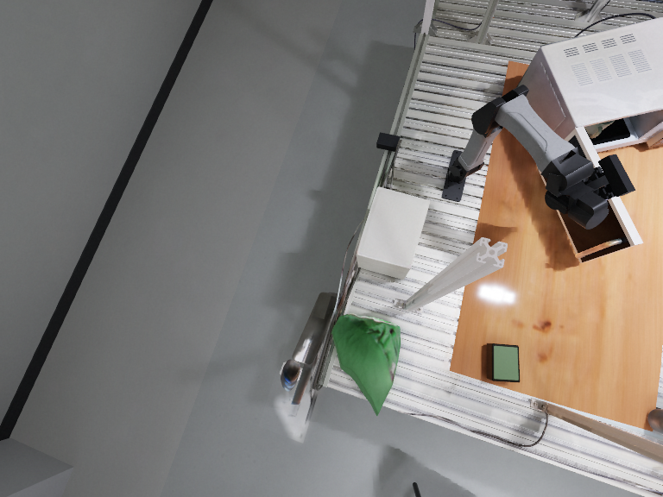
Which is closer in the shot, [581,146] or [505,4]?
[581,146]

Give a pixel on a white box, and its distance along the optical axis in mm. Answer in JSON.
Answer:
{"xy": [375, 249], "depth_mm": 1020}

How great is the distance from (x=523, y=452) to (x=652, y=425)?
1.218ft

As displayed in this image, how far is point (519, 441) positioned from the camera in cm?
103.3

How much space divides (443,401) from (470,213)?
0.646 metres

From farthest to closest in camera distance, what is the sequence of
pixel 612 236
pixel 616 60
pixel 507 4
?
1. pixel 507 4
2. pixel 616 60
3. pixel 612 236

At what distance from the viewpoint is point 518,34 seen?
1.384 metres

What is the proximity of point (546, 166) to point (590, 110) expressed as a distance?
0.409 m

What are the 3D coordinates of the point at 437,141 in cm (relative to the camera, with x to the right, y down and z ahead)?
(40.6, -41.0, 130.6)

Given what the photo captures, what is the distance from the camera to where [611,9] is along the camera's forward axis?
136.5cm

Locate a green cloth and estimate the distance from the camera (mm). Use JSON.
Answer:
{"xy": [365, 340], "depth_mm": 1081}

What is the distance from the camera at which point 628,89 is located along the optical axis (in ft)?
3.243

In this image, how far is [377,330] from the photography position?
1099 mm

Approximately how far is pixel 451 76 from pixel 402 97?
0.722ft

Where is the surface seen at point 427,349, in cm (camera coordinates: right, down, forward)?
(31.9, 33.6, 112.6)

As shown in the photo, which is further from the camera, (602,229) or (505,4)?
(505,4)

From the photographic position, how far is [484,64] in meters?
1.367

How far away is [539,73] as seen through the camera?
1082 mm

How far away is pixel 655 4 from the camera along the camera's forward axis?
1348 millimetres
